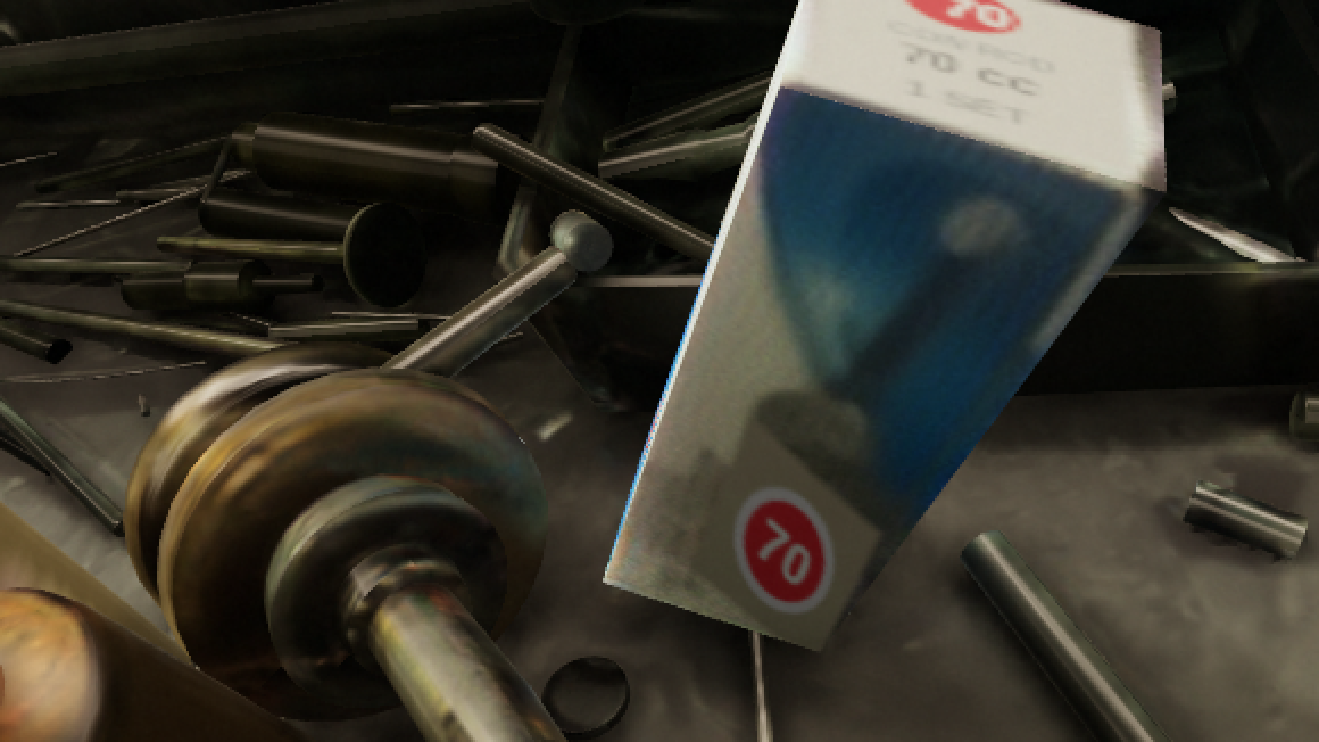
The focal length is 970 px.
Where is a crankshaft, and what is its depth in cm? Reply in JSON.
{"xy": [303, 522], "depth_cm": 20.5}
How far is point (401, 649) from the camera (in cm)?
18.6
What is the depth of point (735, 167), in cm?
30.4
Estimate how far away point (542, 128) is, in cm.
29.8
